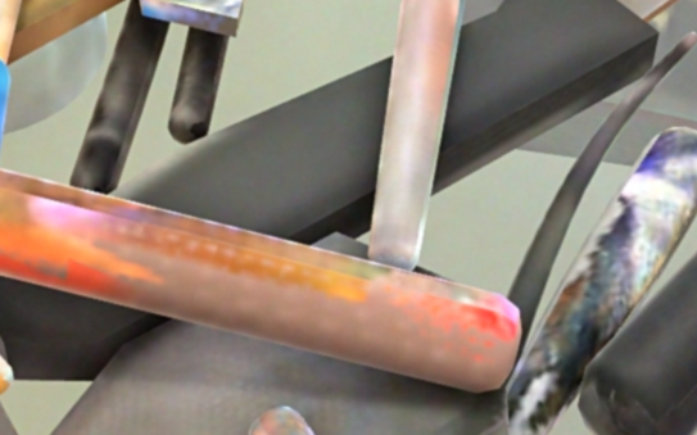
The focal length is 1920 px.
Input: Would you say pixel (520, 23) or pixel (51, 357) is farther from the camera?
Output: pixel (520, 23)
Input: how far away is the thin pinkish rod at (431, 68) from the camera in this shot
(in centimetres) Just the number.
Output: 24.5
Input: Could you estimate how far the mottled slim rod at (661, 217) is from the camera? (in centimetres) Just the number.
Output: 23.8
